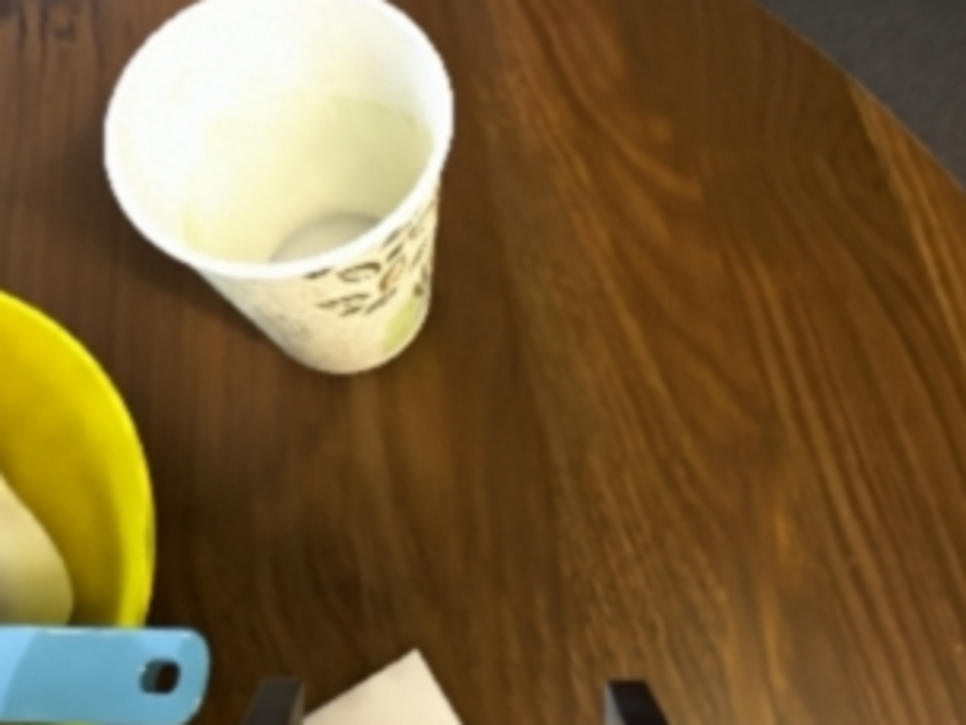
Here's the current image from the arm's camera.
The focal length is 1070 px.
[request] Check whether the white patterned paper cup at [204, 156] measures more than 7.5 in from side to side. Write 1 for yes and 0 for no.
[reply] 0
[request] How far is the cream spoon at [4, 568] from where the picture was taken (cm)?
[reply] The z-distance from the camera to the cream spoon at [4, 568] is 31.2 cm.
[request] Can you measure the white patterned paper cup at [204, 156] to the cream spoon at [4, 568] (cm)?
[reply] From the white patterned paper cup at [204, 156] to the cream spoon at [4, 568] it is 13.3 cm.
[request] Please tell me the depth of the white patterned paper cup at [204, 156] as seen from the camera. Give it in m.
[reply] The white patterned paper cup at [204, 156] appears at a camera distance of 0.318 m.
